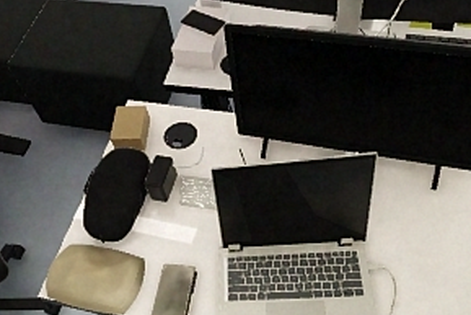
- the small carton near (x=134, y=118) to the black bag near (x=126, y=195) straight line (inches): 10
- the small carton depth (from camera) (inches): 53
- width of the black bag (inches): 6
- the flat rectangular case camera distance (inches): 44
- approx. length of the black bag (inches): 9
